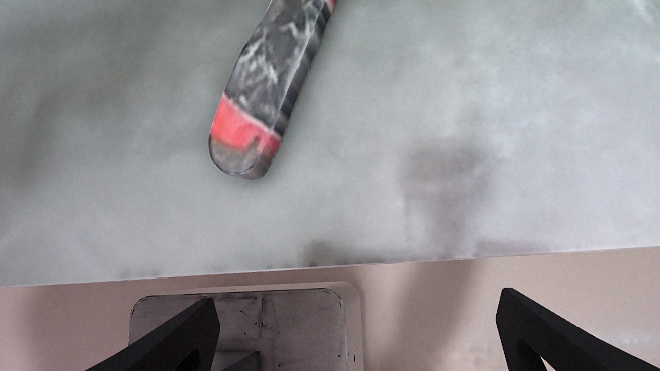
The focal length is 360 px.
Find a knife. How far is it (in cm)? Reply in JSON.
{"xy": [254, 131], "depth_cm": 20.8}
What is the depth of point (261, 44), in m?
0.215
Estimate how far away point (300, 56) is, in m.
0.215
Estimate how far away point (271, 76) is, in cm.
21.2
